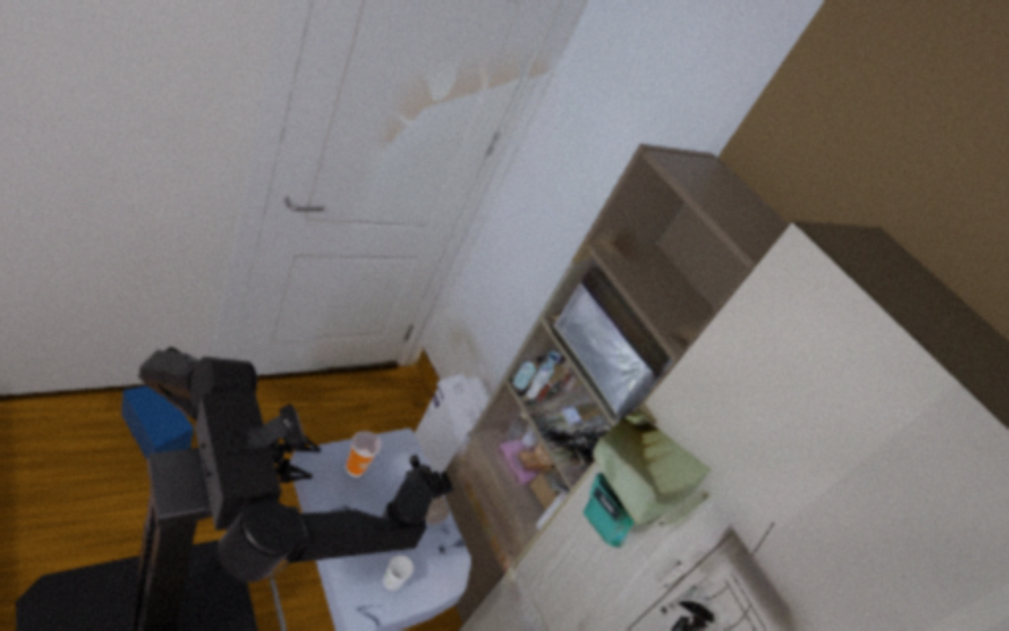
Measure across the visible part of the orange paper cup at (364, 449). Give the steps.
Real span ~ 14.6 cm
Edges: (357, 477), (369, 431)
Span in the image = sqrt((369 - 357)**2 + (477 - 431)**2) = 48 px
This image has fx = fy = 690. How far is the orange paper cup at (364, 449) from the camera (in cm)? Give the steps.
Depth = focal length * real span / span in the image = 690 * 14.6 / 48 = 209.9 cm
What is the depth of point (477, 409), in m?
2.754
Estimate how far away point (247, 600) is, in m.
2.166
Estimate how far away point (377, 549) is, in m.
1.527
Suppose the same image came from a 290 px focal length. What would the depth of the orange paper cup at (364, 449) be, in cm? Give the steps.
Depth = focal length * real span / span in the image = 290 * 14.6 / 48 = 88.2 cm
